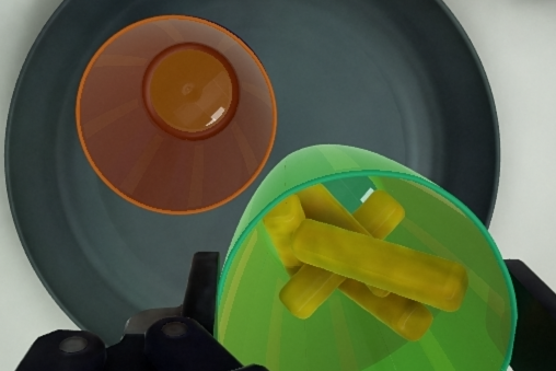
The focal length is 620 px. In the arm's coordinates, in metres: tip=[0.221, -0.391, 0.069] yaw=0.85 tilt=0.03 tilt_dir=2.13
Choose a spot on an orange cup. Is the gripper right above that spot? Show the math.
Orange cup: at (215, 117)
Where the gripper would land: (346, 269)
Error right in the image ≈ -0.043 m
Error up in the image ≈ 0.016 m
Image right, in the arm's axes = (cos(yaw), sin(yaw)) = (cos(0.85), sin(0.85)) = (0.660, 0.751)
Image up, in the arm's axes = (-sin(yaw), cos(yaw)) = (-0.751, 0.660)
Move = error right × image right + error up × image up = -0.043 × (0.660, 0.751) + 0.016 × (-0.751, 0.660) = (-0.040, -0.022) m
Target = tip + move = (0.221, -0.391) + (-0.040, -0.022) = (0.181, -0.413) m
Distance to move = √((-0.040)² + (-0.022)²) = 0.046 m
Lined up (within 0.02 m)? 0.046 ≥ 0.02, so no
